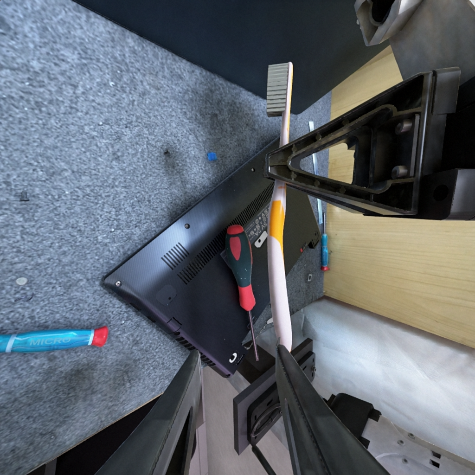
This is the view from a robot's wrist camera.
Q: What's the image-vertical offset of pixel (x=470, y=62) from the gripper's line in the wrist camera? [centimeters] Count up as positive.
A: 13.4
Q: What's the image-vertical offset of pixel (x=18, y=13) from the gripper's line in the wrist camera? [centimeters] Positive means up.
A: 18.4
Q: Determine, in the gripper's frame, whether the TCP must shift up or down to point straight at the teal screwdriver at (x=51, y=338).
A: down
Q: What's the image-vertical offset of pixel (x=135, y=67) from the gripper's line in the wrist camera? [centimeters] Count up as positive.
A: 17.2
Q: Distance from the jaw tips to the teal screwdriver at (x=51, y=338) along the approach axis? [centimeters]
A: 3.9
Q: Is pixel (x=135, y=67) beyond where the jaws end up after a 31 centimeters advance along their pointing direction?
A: No
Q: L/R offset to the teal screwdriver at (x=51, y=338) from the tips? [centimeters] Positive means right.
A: -14.0
